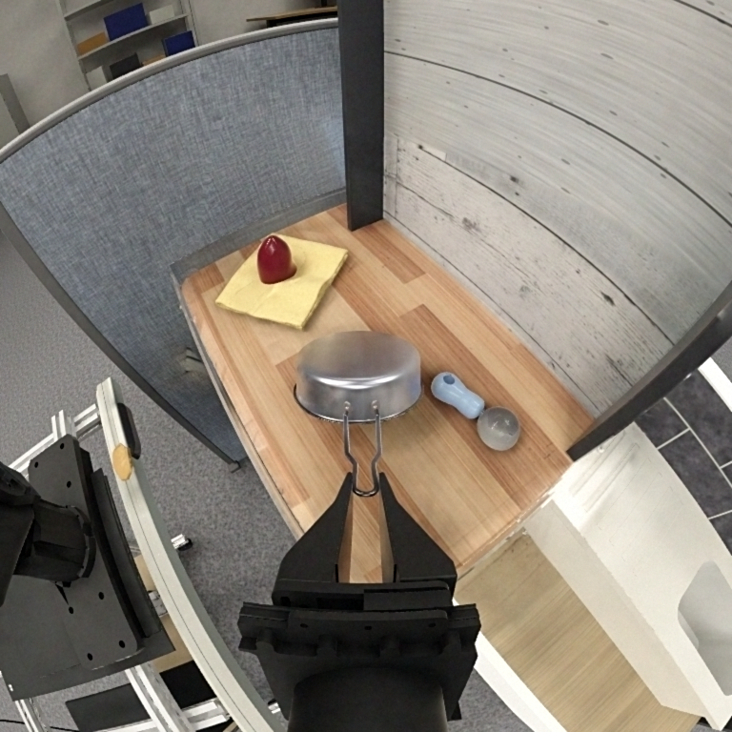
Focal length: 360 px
From the camera, how far is the silver metal pot at [342, 374]?
=> 22.9 centimeters
Report the depth value at the yellow cloth at [309, 288].
=> 34.4 centimeters
How far apart, point to point, are the spot at [277, 294] and the dark red vegetable at [275, 260]?
=> 3.4 centimeters
Is the scoop at [498, 425] less than 20 centimeters away from where the picture was taken?
=> no
please estimate depth for the dark red vegetable at [275, 260]
=> 33.1 centimeters
Give an estimate of the distance between the cupboard door at [535, 710] and the silver metal pot at [342, 374].
=> 40.3 centimeters
Camera-to-spot at [111, 582] range?
=> 18.8 centimeters
Seen from the camera, which is farther off, the spot at [390, 300] or the spot at [460, 436]?
=> the spot at [390, 300]
